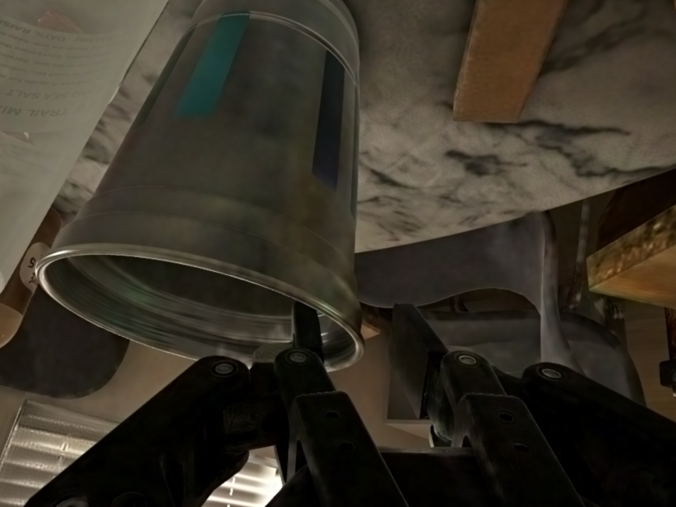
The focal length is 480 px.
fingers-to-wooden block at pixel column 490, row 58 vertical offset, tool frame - up: 8.8 centimetres
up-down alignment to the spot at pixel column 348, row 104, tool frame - up: 7.3 centimetres
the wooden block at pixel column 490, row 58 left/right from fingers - right: 4.9 centimetres
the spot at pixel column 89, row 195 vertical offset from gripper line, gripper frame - up: 1.2 centimetres
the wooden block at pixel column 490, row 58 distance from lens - 16.7 centimetres
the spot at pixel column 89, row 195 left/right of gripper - left
